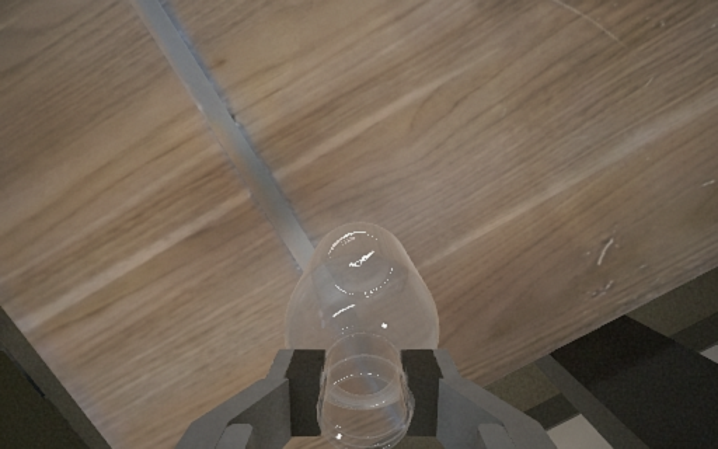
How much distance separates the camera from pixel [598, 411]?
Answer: Pixel [598, 411] sits about 18.5 inches away.
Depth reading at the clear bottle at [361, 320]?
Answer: Roughly 4.1 inches.
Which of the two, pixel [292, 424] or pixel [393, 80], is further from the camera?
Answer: The more distant is pixel [393, 80].
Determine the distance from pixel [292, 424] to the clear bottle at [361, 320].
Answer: Estimated: 1.3 inches.
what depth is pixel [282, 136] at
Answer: 8.7 inches, roughly.
